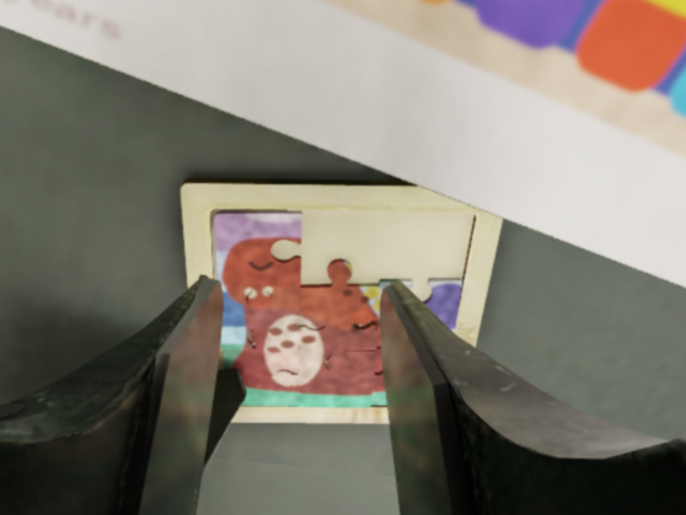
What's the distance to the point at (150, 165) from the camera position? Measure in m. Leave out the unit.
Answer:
0.194
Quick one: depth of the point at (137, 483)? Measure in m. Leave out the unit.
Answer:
0.085
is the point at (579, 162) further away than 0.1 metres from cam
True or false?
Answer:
True.
